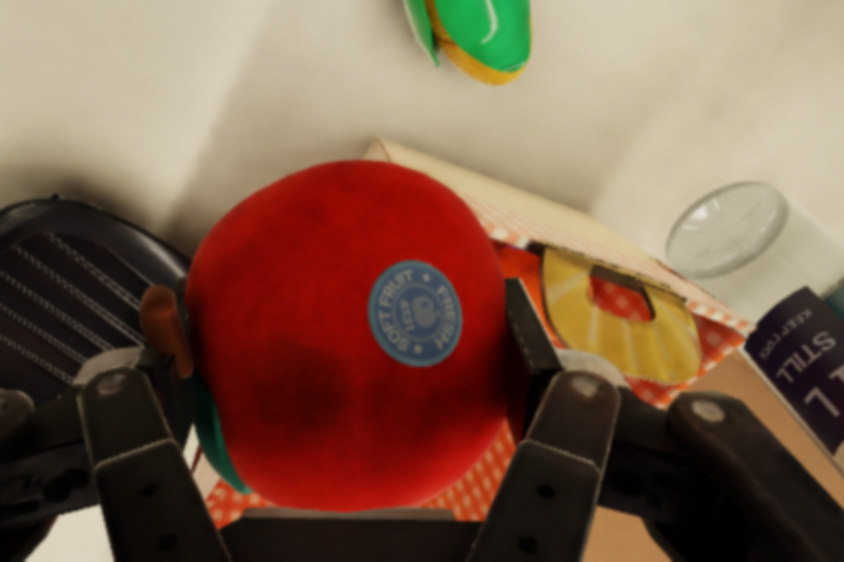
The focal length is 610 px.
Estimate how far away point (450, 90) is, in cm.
28.2
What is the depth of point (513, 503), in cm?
7.9
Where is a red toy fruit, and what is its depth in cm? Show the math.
Pixel: (381, 299)
Edges: (266, 185), (423, 502)
Span in pixels = √((423 − 266)² + (502 − 185)²) = 354 px
Physical span ≈ 7.1 cm
Distance = focal length × physical span ÷ span in pixels = 610 × 7.1 ÷ 354 = 12.2 cm
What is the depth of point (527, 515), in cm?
7.7
